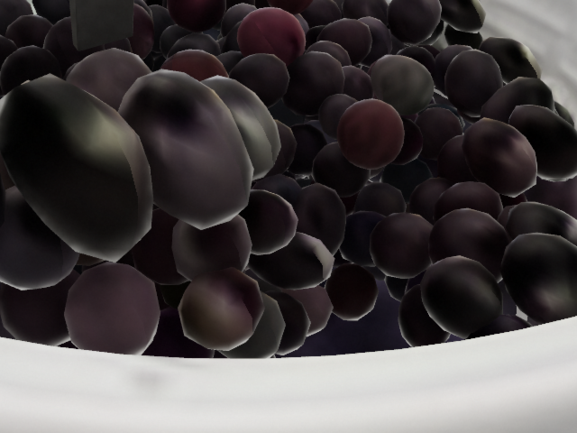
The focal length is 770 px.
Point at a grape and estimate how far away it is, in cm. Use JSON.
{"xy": [63, 145], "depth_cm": 14.2}
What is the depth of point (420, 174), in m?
0.342
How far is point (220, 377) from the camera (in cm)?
13.5
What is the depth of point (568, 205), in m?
0.360
